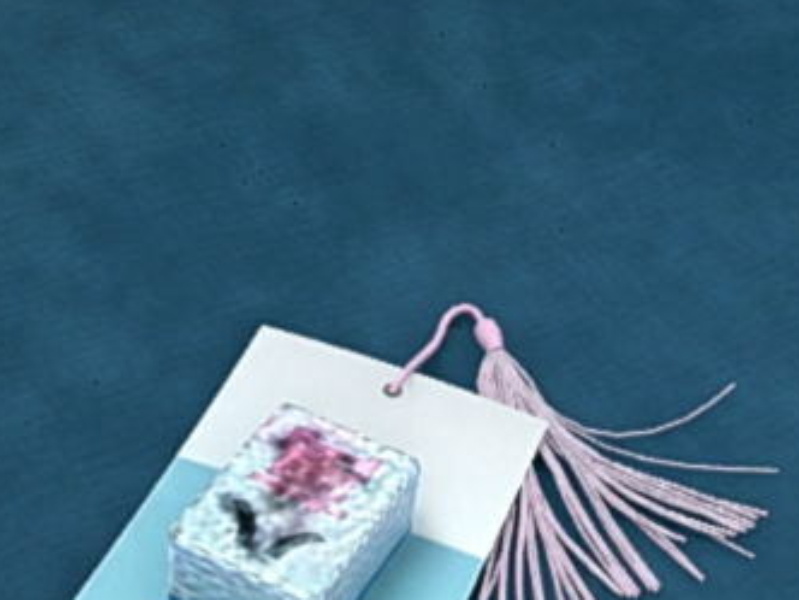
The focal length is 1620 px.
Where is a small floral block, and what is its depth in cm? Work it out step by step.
Location: (328, 521)
Edge pixels: (216, 476), (370, 589)
Size in the image = √((370 − 216)² + (589 − 476)²) = 191 px
True size ≈ 3.7 cm
Distance = focal length × true size ÷ size in the image = 1620 × 3.7 ÷ 191 = 31.4 cm
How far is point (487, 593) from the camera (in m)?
0.325
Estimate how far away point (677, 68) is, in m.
0.479
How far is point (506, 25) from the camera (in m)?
0.483
